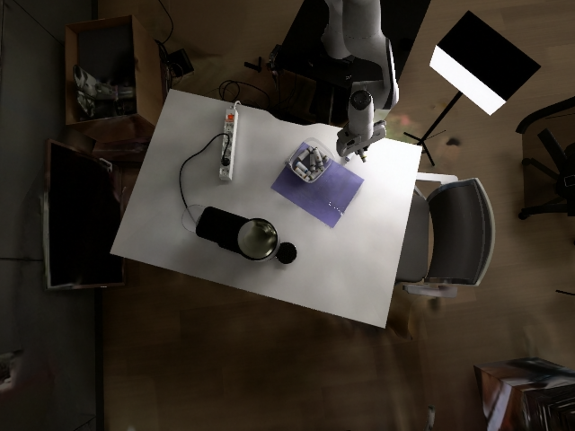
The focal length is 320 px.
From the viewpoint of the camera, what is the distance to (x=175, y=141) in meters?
1.51

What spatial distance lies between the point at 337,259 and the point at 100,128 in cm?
156.5

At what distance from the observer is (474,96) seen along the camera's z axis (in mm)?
1199

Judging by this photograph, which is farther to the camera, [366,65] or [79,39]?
[79,39]

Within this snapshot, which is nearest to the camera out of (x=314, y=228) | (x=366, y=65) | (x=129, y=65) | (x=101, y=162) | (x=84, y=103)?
(x=314, y=228)

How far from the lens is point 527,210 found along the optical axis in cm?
182.7

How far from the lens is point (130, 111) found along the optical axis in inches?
74.50

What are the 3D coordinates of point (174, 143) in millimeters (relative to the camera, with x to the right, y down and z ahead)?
(-510, -329, 1508)

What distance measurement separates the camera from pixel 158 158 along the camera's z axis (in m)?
1.50

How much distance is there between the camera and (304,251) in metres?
1.37

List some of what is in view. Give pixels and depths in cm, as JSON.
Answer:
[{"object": "leaning screen", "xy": [78, 262], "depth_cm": 188.9}, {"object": "white power strip", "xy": [224, 170], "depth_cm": 143.9}, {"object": "black coffee machine", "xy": [225, 231], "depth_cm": 111.0}, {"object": "big carton", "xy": [130, 87], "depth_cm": 192.2}, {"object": "office chair", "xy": [568, 138], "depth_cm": 162.4}, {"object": "photo lamp", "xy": [487, 61], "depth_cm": 107.3}]

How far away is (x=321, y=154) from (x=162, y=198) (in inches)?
28.59

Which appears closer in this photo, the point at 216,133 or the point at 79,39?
the point at 216,133

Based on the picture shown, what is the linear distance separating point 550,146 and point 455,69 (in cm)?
98.8

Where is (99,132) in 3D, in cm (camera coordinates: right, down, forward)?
(-110.1, -48.8, 197.1)

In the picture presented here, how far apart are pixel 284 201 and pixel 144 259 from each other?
64.6 centimetres

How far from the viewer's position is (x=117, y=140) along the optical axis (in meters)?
2.10

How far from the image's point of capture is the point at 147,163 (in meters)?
1.50
